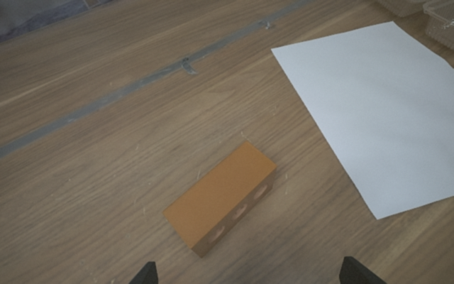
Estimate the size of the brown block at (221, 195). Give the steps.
Physical span ≈ 9.8 cm
Endpoints: (180, 236), (264, 154)
Span in pixels = √((264 − 180)² + (236 − 154)²) = 117 px
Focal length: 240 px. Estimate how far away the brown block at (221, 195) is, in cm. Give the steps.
Distance = focal length × physical span ÷ span in pixels = 240 × 9.8 ÷ 117 = 20.1 cm
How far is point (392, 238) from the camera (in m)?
0.219
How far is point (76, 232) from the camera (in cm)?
24.1
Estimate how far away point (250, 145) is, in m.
0.221
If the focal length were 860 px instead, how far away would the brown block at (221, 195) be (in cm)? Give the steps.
Distance = focal length × physical span ÷ span in pixels = 860 × 9.8 ÷ 117 = 72.0 cm
